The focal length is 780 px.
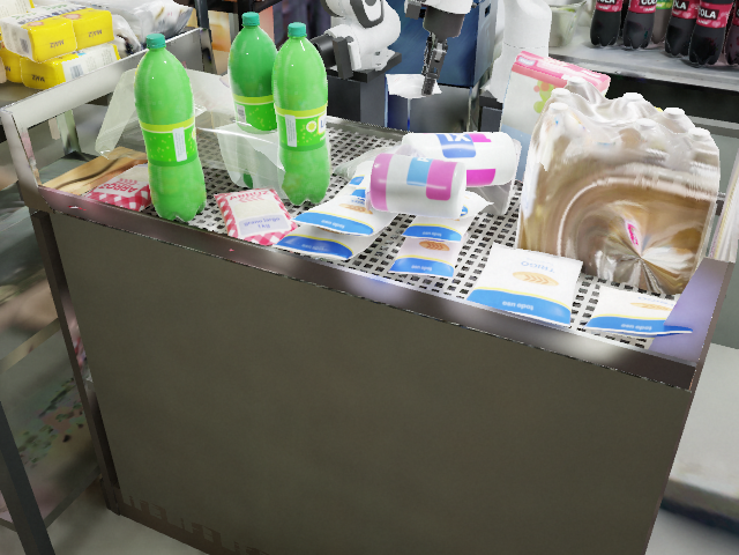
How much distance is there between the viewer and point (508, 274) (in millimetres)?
1238

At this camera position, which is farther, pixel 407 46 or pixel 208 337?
pixel 407 46

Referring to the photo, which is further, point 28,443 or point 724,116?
point 724,116

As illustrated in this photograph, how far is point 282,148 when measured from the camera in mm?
1475

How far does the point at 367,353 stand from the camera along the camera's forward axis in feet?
4.388

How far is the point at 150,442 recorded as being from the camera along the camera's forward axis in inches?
70.76

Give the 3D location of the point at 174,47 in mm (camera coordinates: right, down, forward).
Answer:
(-464, -547, 1853)

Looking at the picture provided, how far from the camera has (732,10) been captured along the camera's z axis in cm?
264.4

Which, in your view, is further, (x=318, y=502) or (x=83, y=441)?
(x=83, y=441)

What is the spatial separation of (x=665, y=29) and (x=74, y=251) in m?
2.230

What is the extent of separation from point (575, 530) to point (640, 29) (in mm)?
2000

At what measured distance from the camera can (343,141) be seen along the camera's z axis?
179.9 centimetres

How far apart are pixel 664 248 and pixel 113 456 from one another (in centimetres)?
137.3

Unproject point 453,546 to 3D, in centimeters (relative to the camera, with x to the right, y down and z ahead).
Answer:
(16.2, 51.9, 150.2)

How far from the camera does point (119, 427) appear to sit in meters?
1.824

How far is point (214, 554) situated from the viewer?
1933 millimetres

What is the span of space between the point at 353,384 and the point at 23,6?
1.107 m
